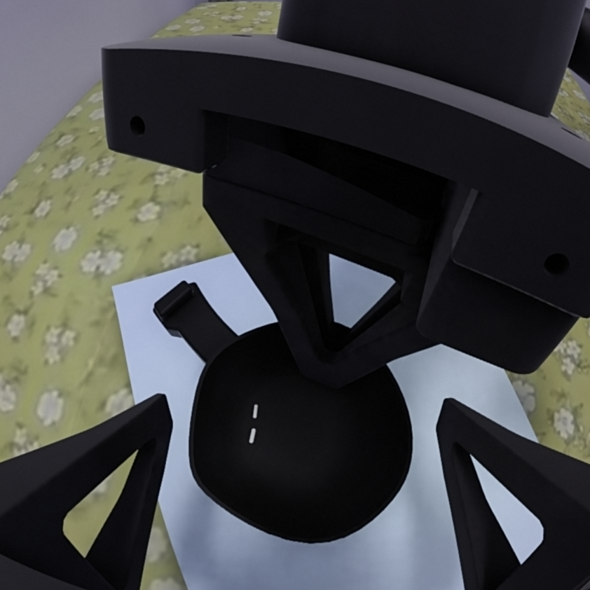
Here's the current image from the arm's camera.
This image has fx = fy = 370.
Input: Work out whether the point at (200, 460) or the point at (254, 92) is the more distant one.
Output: the point at (200, 460)
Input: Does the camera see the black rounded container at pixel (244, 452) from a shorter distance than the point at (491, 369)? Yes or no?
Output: yes
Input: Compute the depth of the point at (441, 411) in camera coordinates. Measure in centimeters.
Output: 10.7cm
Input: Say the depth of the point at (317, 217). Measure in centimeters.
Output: 6.3cm
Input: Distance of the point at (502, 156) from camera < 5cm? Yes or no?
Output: yes
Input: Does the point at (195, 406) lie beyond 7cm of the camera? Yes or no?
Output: yes
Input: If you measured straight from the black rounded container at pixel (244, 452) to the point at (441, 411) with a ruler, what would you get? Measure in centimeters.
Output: 6.7cm
